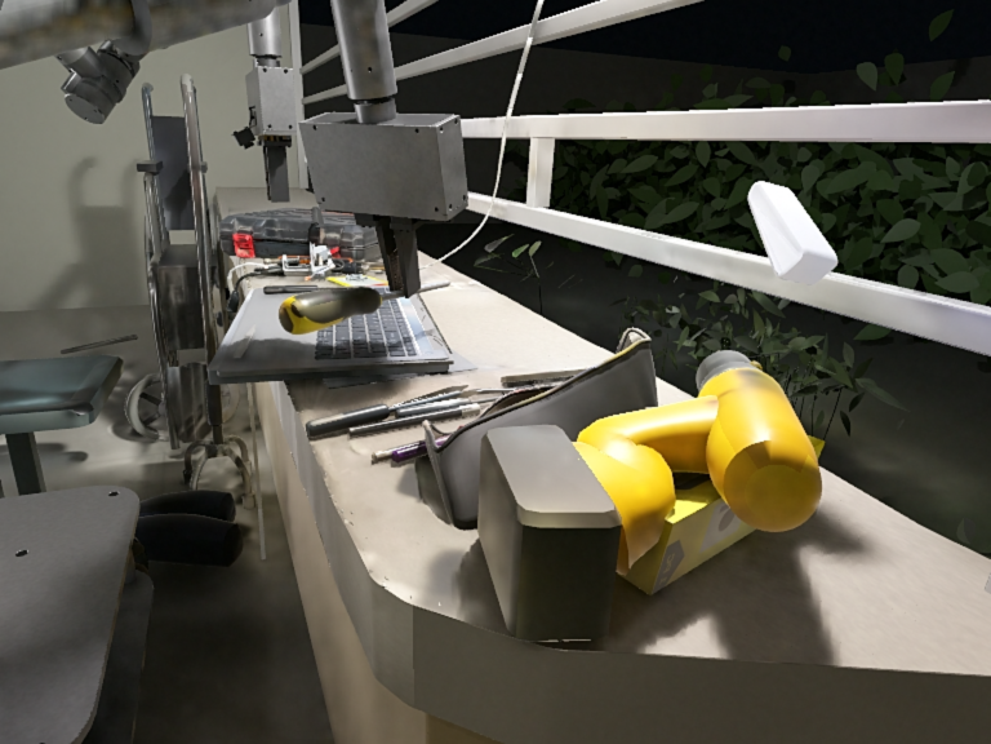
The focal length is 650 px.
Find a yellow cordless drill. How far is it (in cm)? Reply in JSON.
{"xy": [742, 420], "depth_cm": 33.7}
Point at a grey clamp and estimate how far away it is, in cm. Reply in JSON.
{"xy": [298, 271], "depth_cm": 109.1}
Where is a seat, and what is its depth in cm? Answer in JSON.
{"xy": [43, 393], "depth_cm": 114.9}
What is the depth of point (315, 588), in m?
0.889
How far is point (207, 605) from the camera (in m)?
1.107
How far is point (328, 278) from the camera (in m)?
1.092
